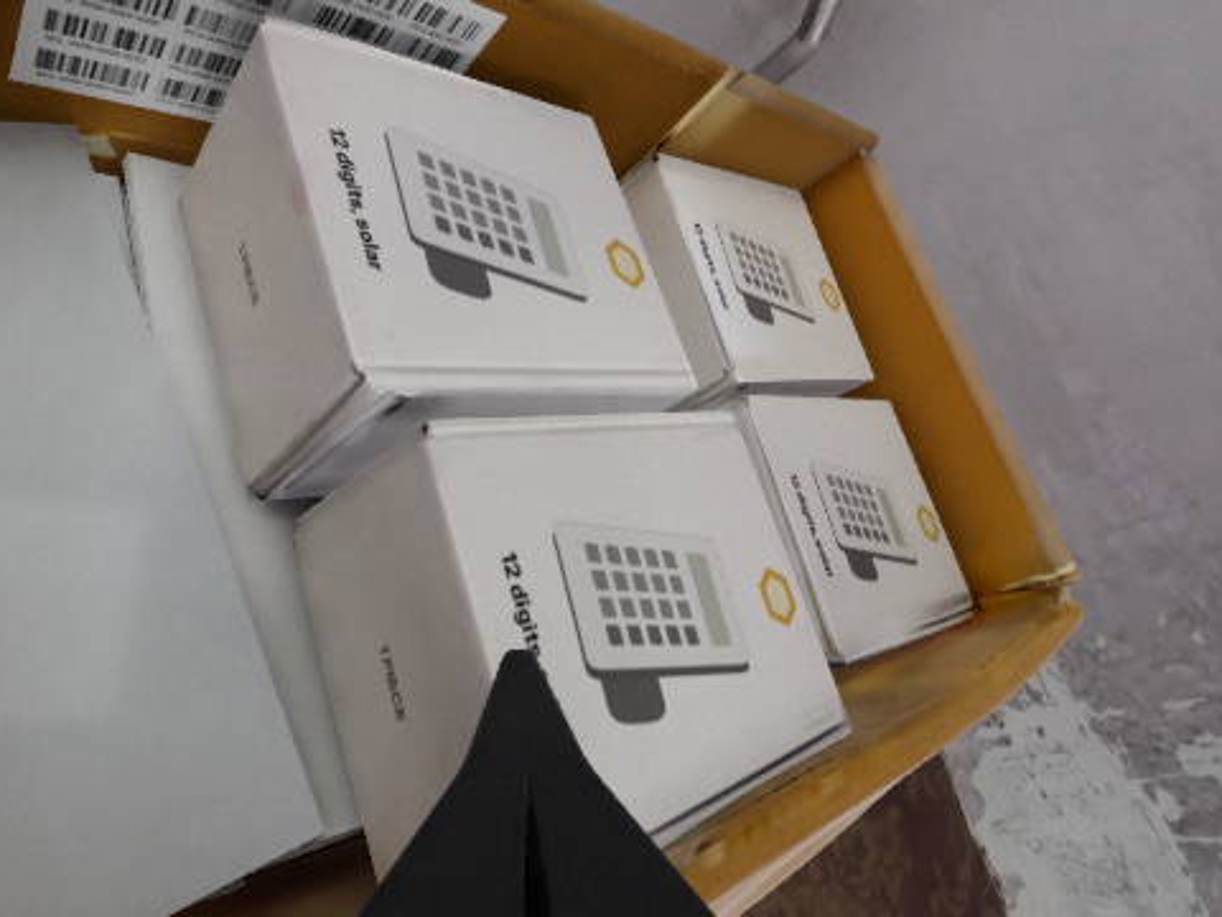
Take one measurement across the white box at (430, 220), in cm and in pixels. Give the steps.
Physical size ≈ 17.0 cm
Edges: (196, 280), (613, 174)
Size in the image = √((613 - 196)² + (280 - 174)²) = 430 px
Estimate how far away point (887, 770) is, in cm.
26.6
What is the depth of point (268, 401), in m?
0.256
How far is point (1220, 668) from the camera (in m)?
0.549
